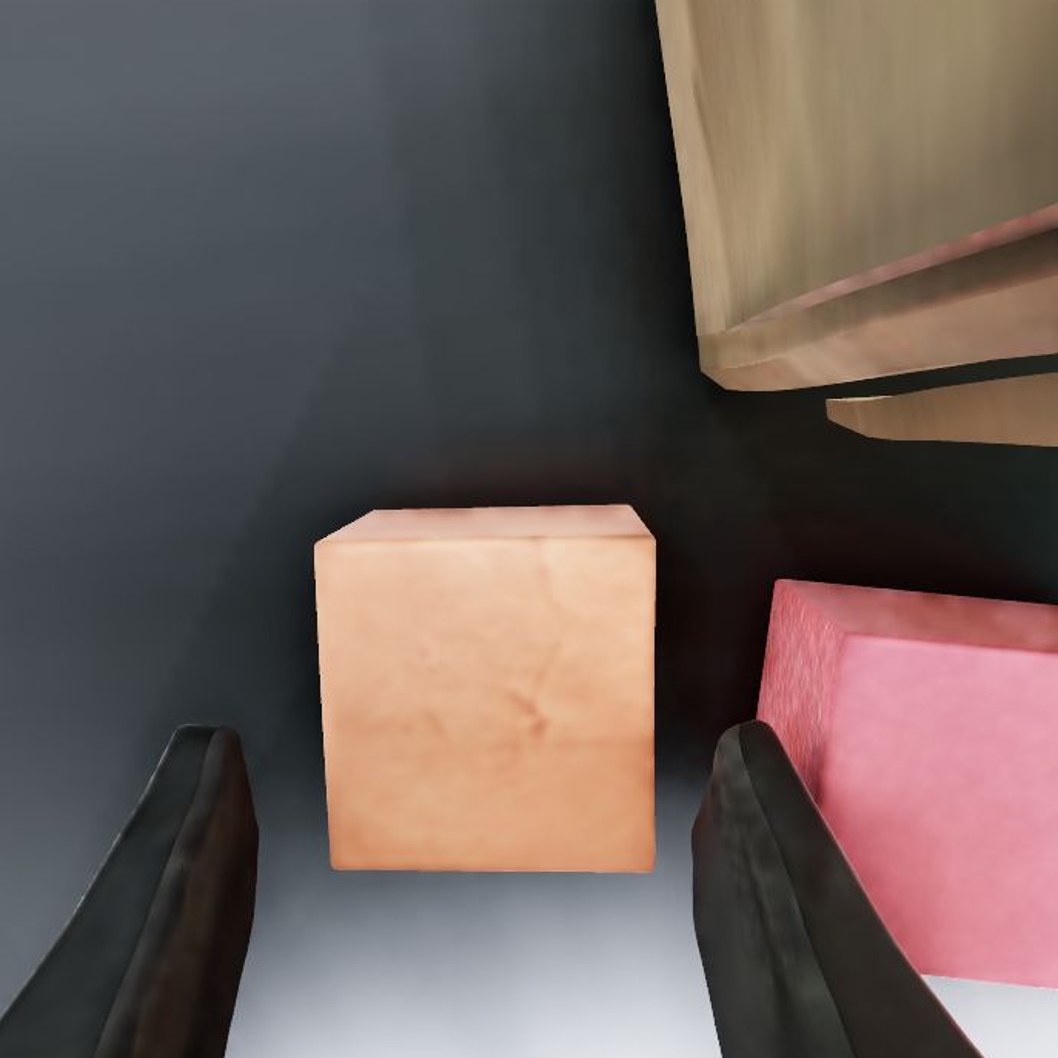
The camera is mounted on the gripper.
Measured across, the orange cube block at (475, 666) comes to 3.4 centimetres.
